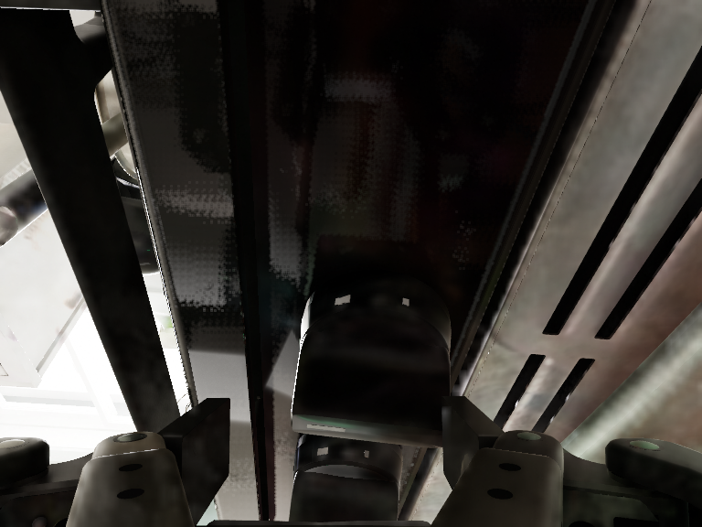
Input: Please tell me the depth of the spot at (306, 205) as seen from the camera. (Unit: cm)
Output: ~13.3 centimetres
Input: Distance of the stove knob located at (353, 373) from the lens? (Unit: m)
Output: ~0.137 metres
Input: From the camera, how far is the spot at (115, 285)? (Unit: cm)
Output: ~16.5 centimetres
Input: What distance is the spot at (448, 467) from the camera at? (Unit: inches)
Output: ~4.8 inches
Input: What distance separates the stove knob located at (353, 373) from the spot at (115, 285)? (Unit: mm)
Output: ~94 millimetres
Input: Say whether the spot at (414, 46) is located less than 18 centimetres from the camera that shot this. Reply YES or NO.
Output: YES
